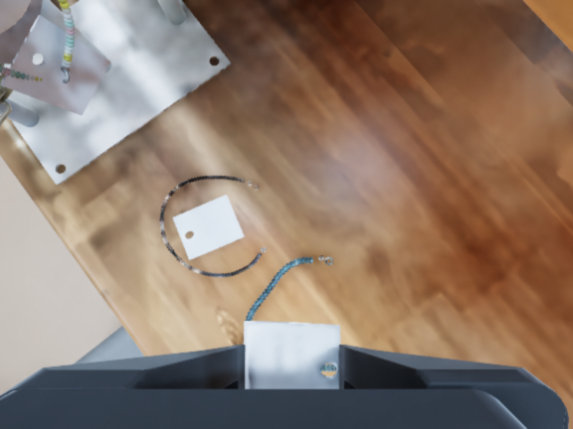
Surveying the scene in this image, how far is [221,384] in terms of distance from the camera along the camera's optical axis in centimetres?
8.7

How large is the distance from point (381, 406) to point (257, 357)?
0.083 meters

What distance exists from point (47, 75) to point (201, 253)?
116 mm

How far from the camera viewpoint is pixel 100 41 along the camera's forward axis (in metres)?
0.225

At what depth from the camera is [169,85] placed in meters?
0.220

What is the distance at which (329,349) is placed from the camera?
118 millimetres

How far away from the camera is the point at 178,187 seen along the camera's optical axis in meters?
0.211

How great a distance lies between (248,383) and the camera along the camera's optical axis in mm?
117

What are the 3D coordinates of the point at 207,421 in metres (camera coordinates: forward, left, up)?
(0.040, 0.010, -0.025)

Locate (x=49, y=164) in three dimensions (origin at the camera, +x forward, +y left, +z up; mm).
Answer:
(217, 153, 32)

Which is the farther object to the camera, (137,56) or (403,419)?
(137,56)

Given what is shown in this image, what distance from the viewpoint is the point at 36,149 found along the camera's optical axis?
8.61 inches

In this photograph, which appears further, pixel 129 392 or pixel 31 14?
pixel 31 14

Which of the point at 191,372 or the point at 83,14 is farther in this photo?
the point at 83,14

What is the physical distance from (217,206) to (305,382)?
0.125 meters

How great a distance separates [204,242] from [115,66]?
0.438 ft

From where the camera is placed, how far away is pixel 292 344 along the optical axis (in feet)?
0.385
